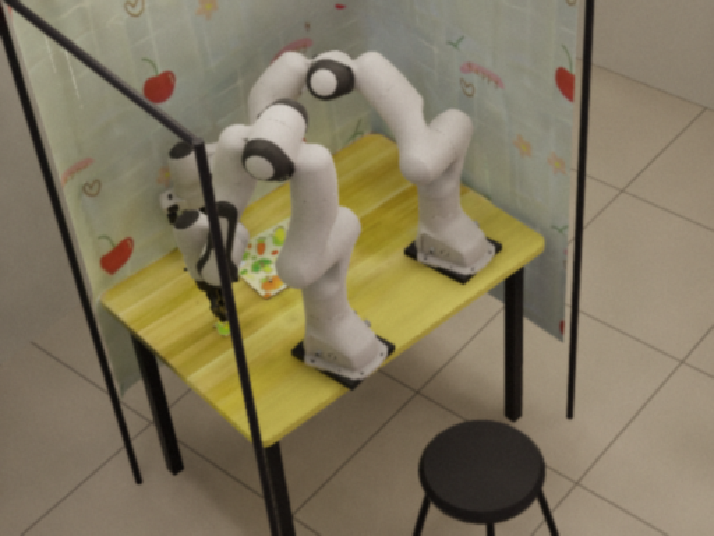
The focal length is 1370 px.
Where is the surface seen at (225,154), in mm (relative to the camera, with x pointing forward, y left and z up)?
(3090, 297, 256)

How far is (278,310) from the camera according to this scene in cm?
362.3

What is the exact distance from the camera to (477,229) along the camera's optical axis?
3.66 meters

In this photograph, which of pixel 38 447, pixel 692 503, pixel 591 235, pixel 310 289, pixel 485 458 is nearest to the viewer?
pixel 310 289

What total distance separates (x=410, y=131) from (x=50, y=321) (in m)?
1.80

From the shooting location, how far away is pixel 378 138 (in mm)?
4118

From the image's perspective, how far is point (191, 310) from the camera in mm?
3648

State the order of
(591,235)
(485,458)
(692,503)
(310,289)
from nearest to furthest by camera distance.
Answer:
(310,289), (485,458), (692,503), (591,235)

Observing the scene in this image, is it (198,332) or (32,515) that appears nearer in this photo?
(198,332)

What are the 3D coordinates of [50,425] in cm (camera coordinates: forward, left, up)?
(437.6, 97.6, -50.0)

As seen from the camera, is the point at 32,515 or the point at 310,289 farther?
the point at 32,515

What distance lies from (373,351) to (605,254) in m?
1.58

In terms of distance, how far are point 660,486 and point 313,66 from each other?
5.368ft

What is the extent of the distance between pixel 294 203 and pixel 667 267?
196.9 cm

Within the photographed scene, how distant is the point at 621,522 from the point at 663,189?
1490 millimetres

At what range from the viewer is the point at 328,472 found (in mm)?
4154

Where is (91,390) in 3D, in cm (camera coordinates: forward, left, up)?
(447.2, 86.6, -39.8)

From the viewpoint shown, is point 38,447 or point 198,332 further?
point 38,447

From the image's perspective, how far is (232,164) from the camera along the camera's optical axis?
309.6 centimetres

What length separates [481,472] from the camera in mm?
3532

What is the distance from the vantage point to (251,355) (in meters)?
3.51

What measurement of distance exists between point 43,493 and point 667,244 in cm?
224.7

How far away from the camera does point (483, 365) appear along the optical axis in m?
4.42
